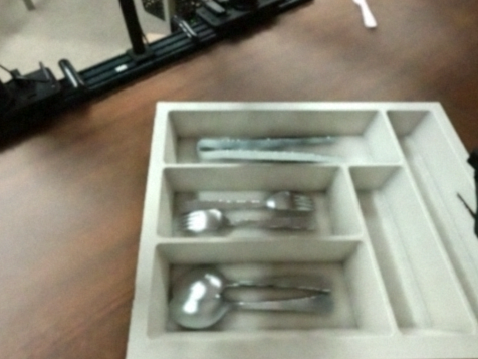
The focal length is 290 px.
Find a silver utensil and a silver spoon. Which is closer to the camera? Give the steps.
Silver utensil: pixel (287, 198), depth ≈ 39.3 cm
Silver spoon: pixel (193, 319), depth ≈ 31.8 cm
Depths: 31.8 < 39.3
Closer: silver spoon
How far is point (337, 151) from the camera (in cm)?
45.9
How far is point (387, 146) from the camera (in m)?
0.42
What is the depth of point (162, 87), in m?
0.53
